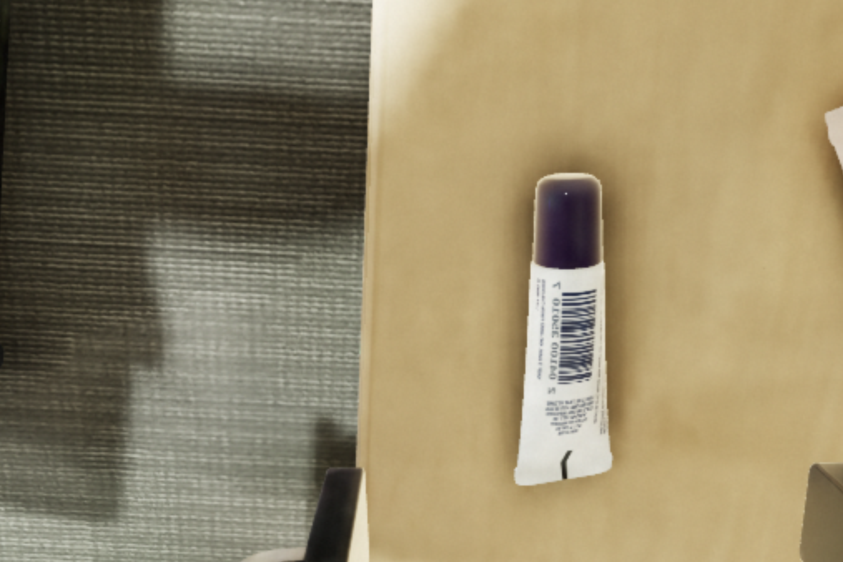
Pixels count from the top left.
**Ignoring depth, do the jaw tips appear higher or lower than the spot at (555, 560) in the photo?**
The jaw tips are higher in the photo.

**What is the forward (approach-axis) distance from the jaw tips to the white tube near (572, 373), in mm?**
Roughly 38 mm.

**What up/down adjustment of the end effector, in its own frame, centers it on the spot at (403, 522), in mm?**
It's 40 mm down in the gripper's frame.

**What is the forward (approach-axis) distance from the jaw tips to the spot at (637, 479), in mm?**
Roughly 53 mm.

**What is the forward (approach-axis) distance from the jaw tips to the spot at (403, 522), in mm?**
Roughly 53 mm.

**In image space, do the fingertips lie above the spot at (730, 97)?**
No.

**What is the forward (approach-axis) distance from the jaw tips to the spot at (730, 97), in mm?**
Roughly 53 mm.

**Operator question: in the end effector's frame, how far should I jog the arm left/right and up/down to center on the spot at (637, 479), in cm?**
It's 2.9 cm right and 2.5 cm down.

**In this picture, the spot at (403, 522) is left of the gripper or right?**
Hmm, left.

